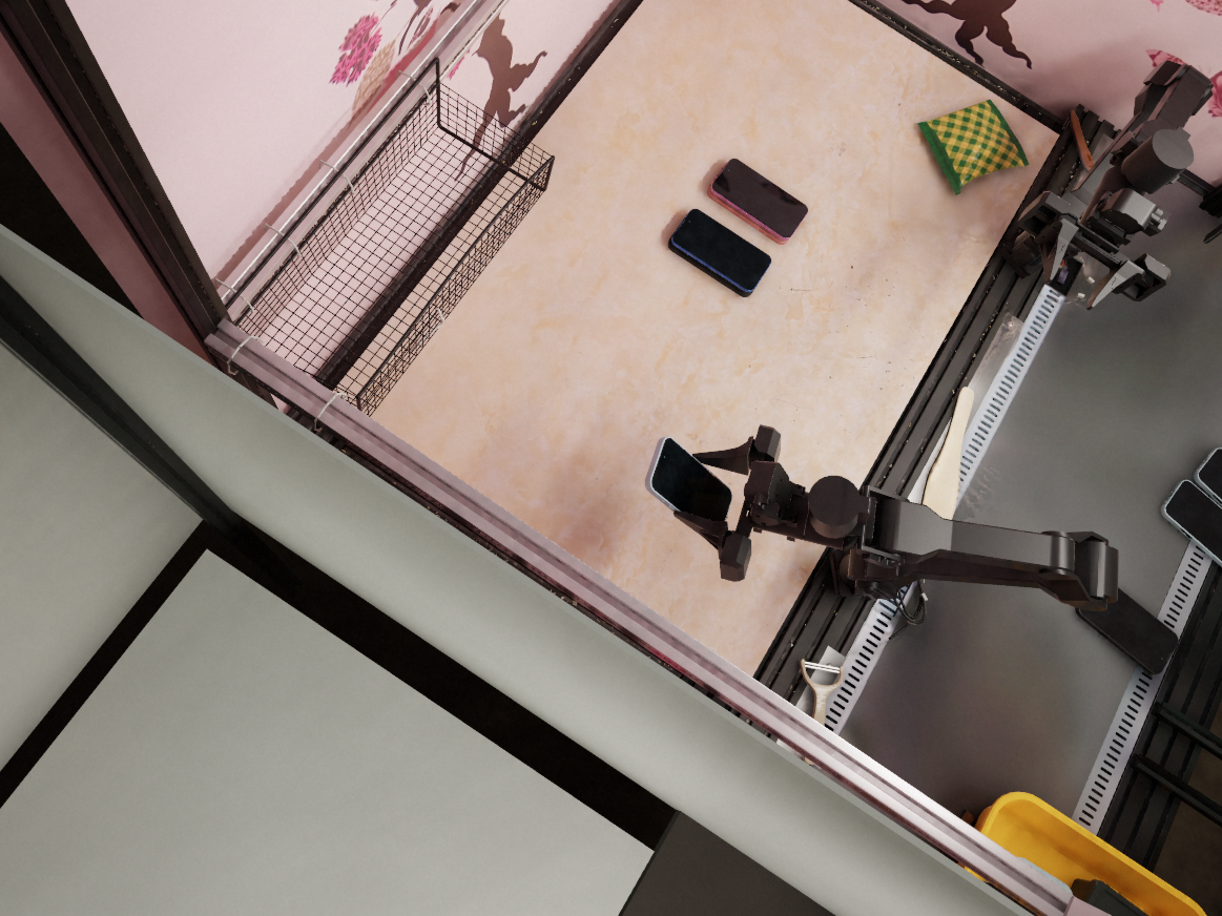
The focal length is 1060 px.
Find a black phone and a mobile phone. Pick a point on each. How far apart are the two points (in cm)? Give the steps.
Black phone: pixel (703, 241), depth ≈ 159.0 cm
Mobile phone: pixel (1207, 528), depth ≈ 159.7 cm
Difference across the image ≈ 87.9 cm
Depth difference = 159.7 - 159.0 = 0.7 cm
Distance = sqrt(difference across the image^2 + depth difference^2) = sqrt(87.9^2 + 0.7^2) = 87.9 cm
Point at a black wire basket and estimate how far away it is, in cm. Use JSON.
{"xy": [523, 186], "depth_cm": 114.2}
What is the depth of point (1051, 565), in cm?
118.7
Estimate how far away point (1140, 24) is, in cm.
161.7
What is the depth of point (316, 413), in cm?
99.8
